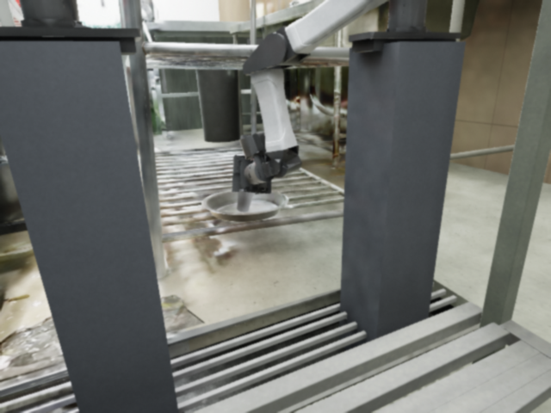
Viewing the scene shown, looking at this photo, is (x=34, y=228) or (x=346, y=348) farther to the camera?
(x=346, y=348)

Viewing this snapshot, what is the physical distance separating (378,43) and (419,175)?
0.243 metres

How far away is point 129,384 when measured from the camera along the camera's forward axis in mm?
574

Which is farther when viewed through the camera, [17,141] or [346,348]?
[346,348]

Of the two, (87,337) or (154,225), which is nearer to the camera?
(87,337)

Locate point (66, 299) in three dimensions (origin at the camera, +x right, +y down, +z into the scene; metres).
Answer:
(-0.282, 0.126, 0.496)

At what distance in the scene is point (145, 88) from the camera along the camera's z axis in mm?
844

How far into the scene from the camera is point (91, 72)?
42.8cm

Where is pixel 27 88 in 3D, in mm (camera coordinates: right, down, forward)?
(-275, -132, 409)

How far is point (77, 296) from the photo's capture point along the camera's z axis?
19.70 inches

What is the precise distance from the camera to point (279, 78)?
2.735 feet

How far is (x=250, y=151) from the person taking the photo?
90.3 cm

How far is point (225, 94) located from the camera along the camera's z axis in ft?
9.232

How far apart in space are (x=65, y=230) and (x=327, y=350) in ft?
1.798

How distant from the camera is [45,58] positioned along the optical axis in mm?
407

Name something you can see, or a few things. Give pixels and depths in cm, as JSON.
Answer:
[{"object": "tall black container", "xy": [224, 104], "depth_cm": 283.4}]

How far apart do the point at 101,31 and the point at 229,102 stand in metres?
2.477

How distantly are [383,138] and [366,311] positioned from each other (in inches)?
14.65
